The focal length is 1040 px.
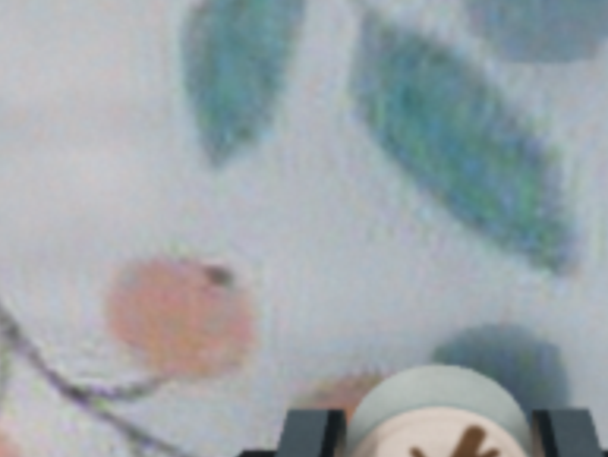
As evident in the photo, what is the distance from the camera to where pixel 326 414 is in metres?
0.13

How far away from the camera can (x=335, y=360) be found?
0.509 feet

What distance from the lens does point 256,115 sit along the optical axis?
0.14 meters

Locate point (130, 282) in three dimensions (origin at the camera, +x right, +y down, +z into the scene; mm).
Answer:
(-25, 8, 154)

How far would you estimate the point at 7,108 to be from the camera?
5.78 inches

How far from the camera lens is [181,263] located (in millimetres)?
152

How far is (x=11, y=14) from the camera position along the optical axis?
14.2 centimetres

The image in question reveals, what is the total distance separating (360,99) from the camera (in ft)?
0.46

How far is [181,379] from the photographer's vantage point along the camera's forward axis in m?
0.16

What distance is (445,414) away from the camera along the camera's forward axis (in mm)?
124

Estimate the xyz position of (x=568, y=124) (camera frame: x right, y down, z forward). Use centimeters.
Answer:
(3.6, -1.4, 13.9)

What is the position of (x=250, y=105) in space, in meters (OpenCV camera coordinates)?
(-0.007, -0.017, 0.143)
